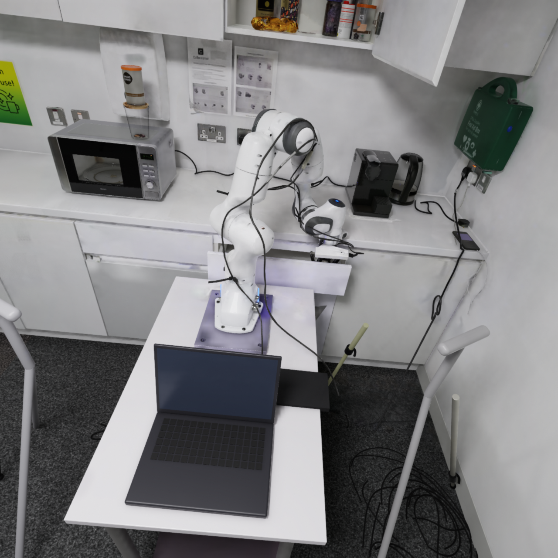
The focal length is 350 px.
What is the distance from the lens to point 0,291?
5.767 ft

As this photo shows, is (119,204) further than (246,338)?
Yes

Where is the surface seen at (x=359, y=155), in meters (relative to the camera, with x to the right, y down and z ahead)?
(0.385, -0.586, 1.659)

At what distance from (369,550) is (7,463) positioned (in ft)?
5.126

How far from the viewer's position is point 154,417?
984 millimetres

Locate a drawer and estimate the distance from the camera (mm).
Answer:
(146, 240), 1550 mm

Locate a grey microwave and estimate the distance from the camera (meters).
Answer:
(122, 166), 1.491 meters

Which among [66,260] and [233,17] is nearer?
[233,17]

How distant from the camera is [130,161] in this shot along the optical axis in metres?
1.479

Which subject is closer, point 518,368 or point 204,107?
point 518,368

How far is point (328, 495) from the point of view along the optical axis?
1530 mm

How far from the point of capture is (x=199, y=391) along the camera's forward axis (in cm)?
94.3

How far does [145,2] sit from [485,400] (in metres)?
2.027

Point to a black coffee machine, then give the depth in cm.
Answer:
[372,166], 157.4 cm

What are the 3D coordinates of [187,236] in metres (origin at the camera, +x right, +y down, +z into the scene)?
(-0.402, -0.186, 1.529)

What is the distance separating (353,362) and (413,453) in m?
1.005

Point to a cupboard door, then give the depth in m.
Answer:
(56, 272), 1.680 m

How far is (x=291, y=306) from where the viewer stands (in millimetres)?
1401

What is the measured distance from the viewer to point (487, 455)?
1.412 meters

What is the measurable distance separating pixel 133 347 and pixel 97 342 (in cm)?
21.2

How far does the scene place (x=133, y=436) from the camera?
3.076ft

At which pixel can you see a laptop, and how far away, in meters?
[233, 453], 0.905 meters
